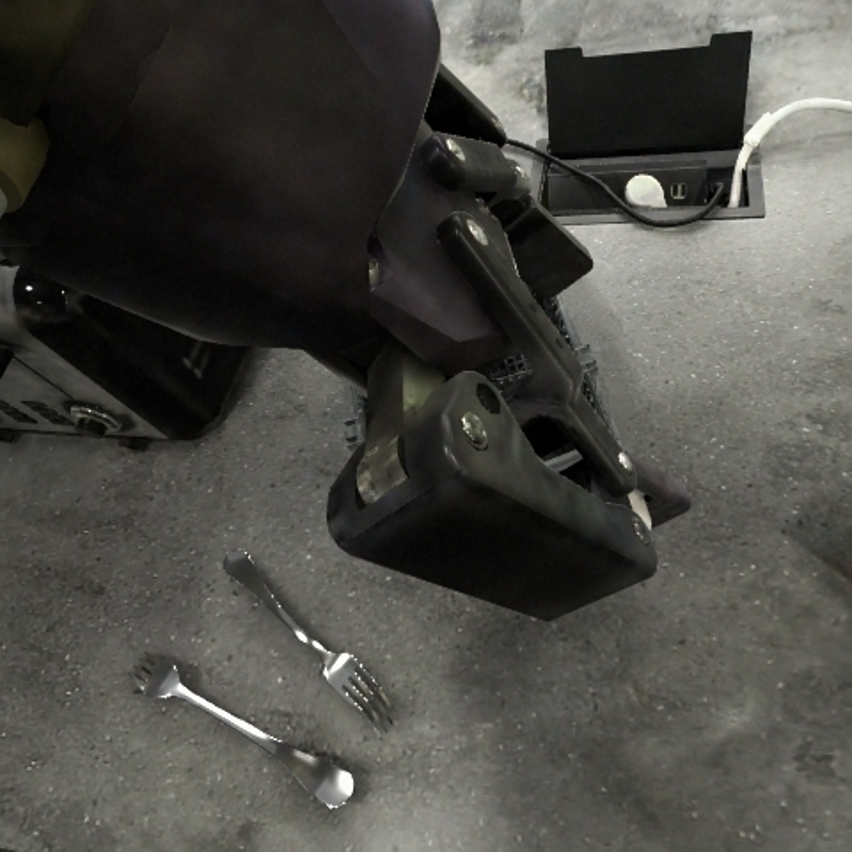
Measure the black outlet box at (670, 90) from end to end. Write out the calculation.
Actual size ≈ 19.8 cm
Edges: (547, 98), (747, 86)
Size in the image = √((747 - 547)² + (98 - 86)²) = 200 px
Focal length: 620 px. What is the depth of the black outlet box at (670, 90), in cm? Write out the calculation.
Distance = focal length × actual size / size in the image = 620 × 19.8 / 200 = 61.4 cm
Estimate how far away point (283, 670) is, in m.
0.42
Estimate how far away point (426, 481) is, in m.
0.08
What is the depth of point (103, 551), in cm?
49.7
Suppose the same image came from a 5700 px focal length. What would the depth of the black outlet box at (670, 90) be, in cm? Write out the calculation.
Distance = focal length × actual size / size in the image = 5700 × 19.8 / 200 = 564.3 cm
